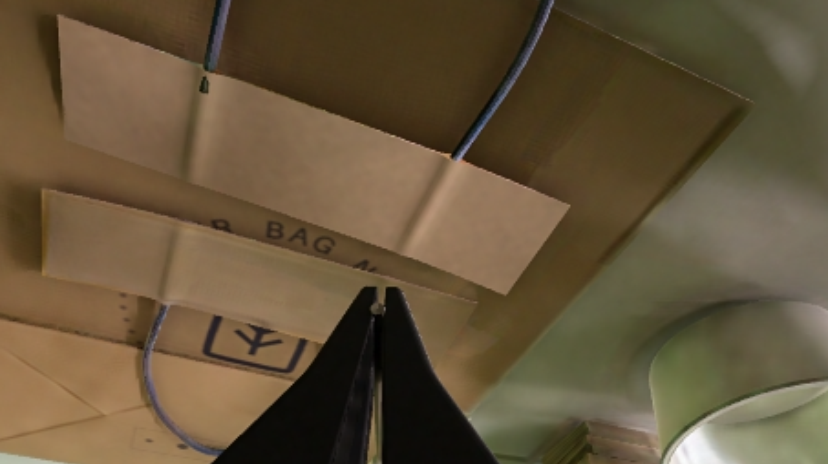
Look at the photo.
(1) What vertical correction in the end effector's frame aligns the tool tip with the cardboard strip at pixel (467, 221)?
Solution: Shift 2.0 centimetres down.
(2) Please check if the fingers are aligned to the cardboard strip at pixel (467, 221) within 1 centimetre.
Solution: no
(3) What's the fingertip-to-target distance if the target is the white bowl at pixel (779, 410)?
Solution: 24.5 centimetres away.
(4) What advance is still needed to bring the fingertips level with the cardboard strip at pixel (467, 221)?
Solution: It's 5.9 centimetres.
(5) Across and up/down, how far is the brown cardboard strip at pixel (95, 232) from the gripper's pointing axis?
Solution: The sideways and vertical offset from the gripper's axis to the brown cardboard strip at pixel (95, 232) is 10.3 centimetres to the left and 2.3 centimetres down.
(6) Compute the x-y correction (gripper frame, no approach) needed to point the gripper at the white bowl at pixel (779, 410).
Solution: It's 18.6 centimetres to the right and 14.3 centimetres down in the gripper's frame.
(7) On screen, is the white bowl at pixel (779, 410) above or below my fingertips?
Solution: The white bowl at pixel (779, 410) appears below the fingertips in the frame.
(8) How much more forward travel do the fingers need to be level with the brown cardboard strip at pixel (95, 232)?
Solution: It's 5.9 centimetres.
